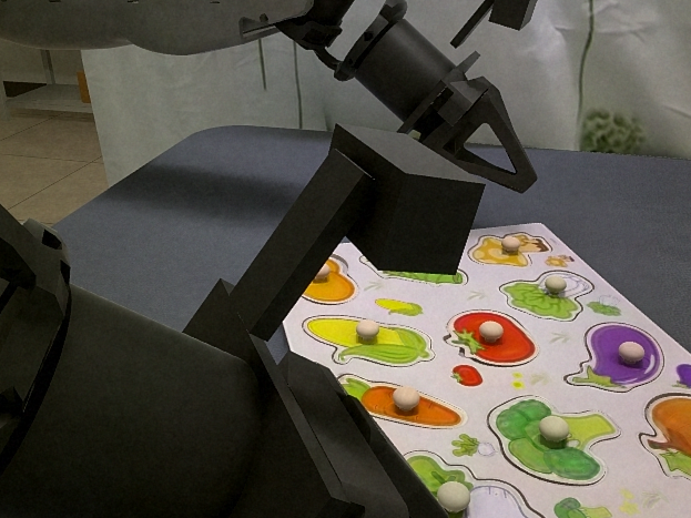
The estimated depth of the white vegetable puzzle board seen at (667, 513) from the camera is 30.0 cm.
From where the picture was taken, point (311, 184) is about 18.0 cm away.
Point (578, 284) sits 47.9 cm from the camera.
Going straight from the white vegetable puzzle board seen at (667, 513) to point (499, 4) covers 32.4 cm.
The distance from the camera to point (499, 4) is 46.6 cm.
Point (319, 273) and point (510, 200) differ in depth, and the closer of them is point (319, 273).
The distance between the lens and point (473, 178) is 16.7 cm.
